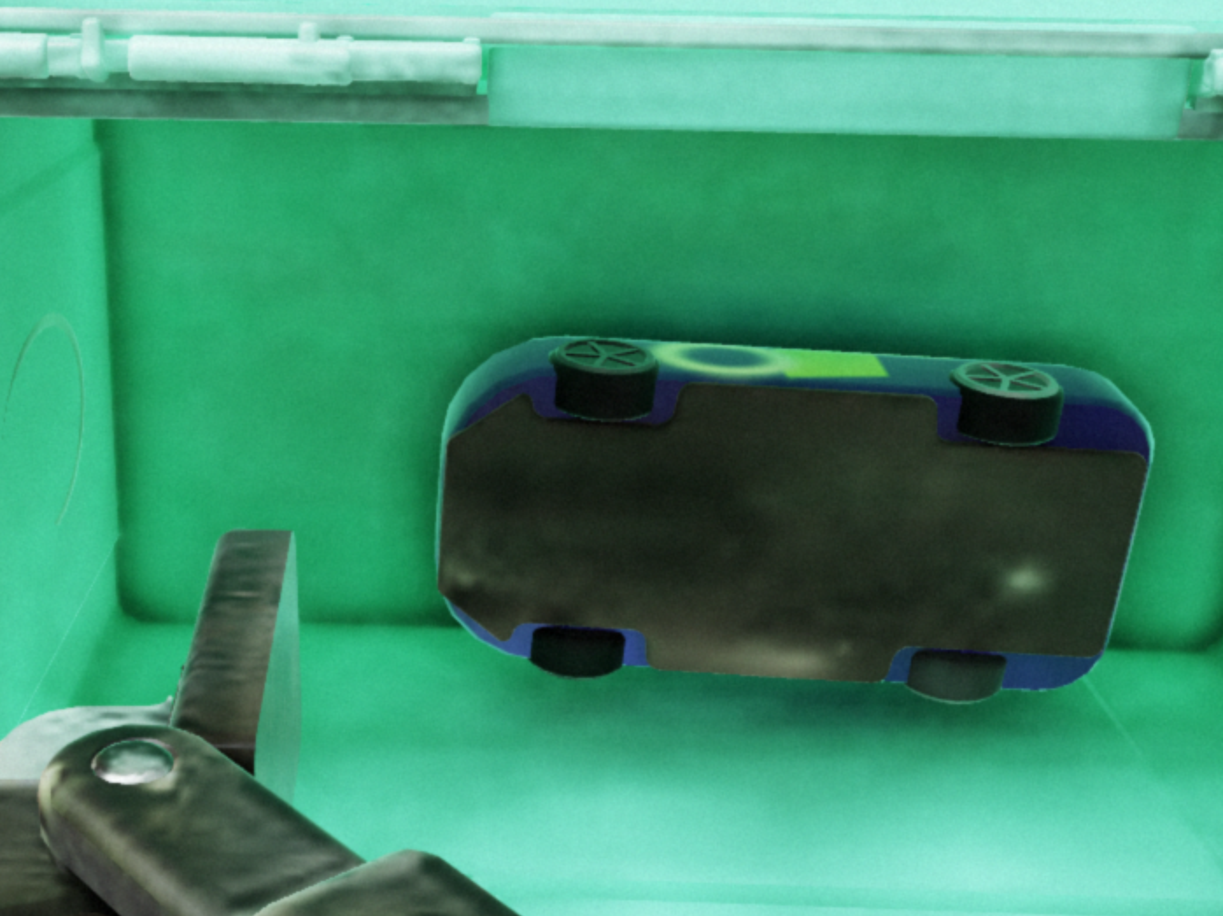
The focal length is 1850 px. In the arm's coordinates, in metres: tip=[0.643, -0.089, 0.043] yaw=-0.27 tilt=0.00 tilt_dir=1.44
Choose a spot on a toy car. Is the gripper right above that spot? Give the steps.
Toy car: at (566, 538)
Where the gripper would land: (745, 530)
Error right in the image ≈ -0.017 m
Error up in the image ≈ -0.002 m
Image right, in the arm's axes = (cos(yaw), sin(yaw)) = (cos(-0.27), sin(-0.27)) = (0.964, -0.267)
Image up, in the arm's axes = (-sin(yaw), cos(yaw)) = (0.267, 0.964)
Move = error right · image right + error up · image up = -0.017 · (0.964, -0.267) + (-0.002) · (0.267, 0.964) = (-0.017, 0.003) m
New position = tip + move = (0.643, -0.089) + (-0.017, 0.003) = (0.626, -0.086) m
Distance to move = √((-0.017)² + 0.003²) = 0.017 m
Lined up (within 0.02 m)? 0.017 < 0.02, so yes
